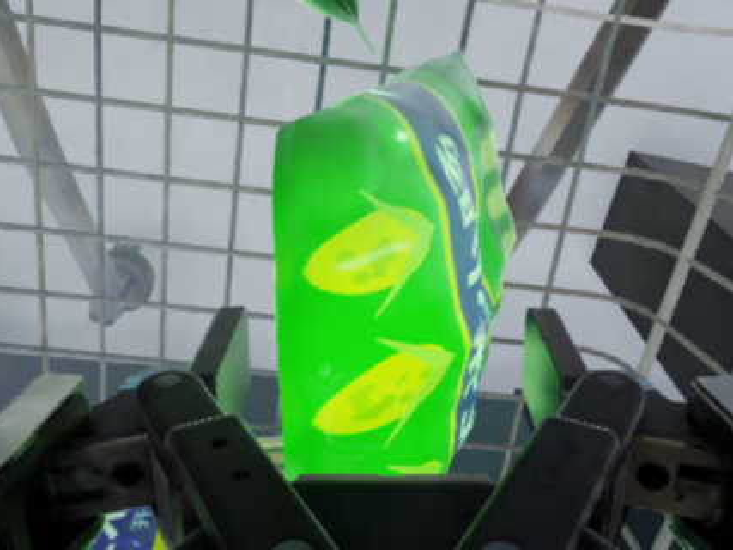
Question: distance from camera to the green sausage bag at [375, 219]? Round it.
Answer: approx. 15 cm

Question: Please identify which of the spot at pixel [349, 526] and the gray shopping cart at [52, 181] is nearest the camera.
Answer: the spot at pixel [349, 526]

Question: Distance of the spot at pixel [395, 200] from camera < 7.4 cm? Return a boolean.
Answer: false

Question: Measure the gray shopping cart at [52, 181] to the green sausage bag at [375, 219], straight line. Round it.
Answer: approx. 36 cm

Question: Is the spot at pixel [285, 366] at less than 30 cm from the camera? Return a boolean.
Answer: true

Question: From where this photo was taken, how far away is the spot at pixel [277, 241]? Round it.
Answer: approx. 13 cm

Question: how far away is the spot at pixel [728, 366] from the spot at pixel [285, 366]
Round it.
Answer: approx. 43 cm

